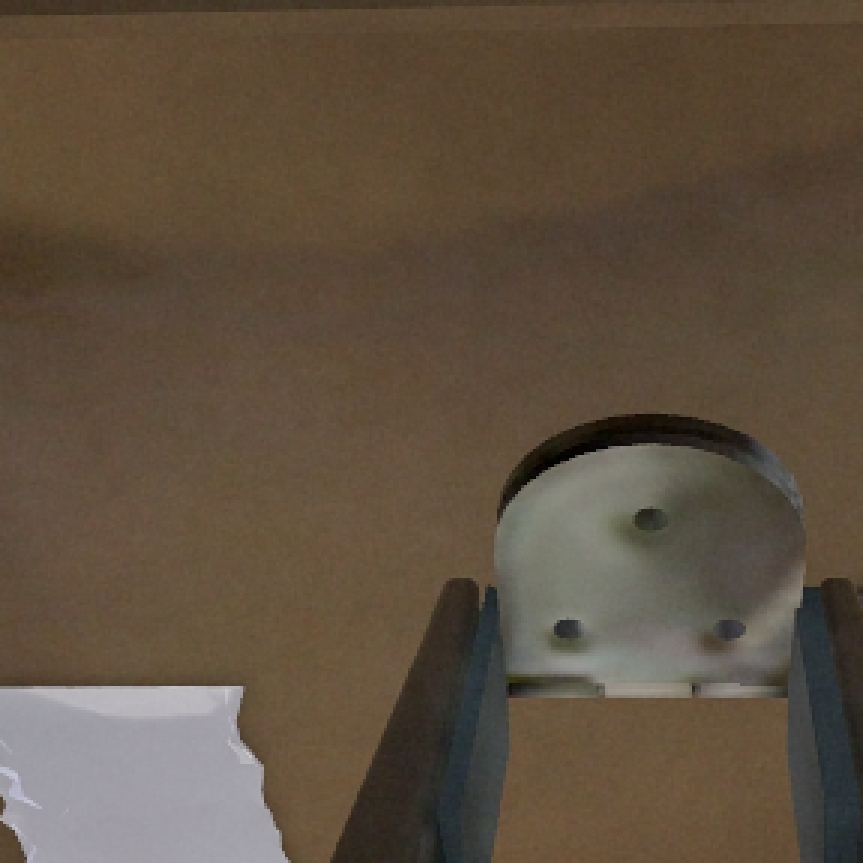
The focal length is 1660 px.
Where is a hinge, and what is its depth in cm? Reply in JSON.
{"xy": [702, 597], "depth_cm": 17.8}
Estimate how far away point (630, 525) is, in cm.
16.9
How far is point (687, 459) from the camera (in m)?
0.163
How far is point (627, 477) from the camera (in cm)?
16.4
